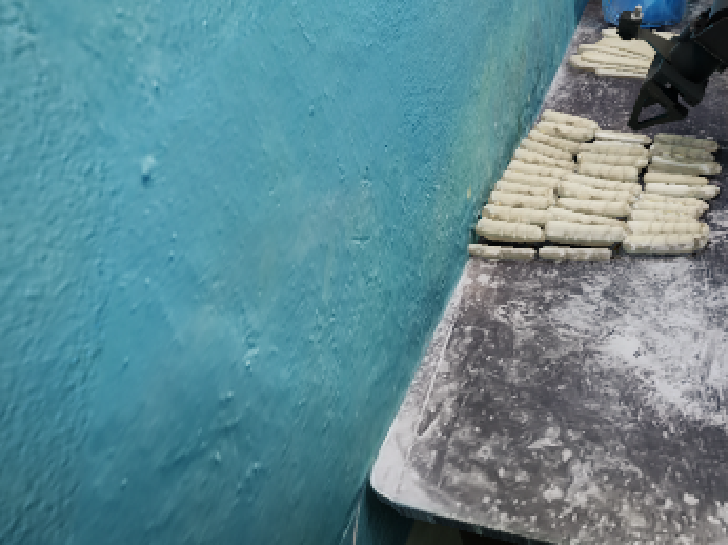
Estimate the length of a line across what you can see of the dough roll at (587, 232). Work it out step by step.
Actual size ≈ 10.0 cm
Opposite edges: (542, 229), (626, 236)
Size in pixels = sqrt((626 - 542)^2 + (236 - 229)^2) = 84 px
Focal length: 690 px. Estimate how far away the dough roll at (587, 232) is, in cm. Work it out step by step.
Distance from the camera = focal length * actual size / size in pixels = 690 * 10.0 / 84 = 82.1 cm
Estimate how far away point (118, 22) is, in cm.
35.8
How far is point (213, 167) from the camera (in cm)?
43.2
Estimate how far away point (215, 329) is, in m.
0.444
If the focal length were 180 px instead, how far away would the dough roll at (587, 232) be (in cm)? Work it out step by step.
Distance from the camera = focal length * actual size / size in pixels = 180 * 10.0 / 84 = 21.4 cm
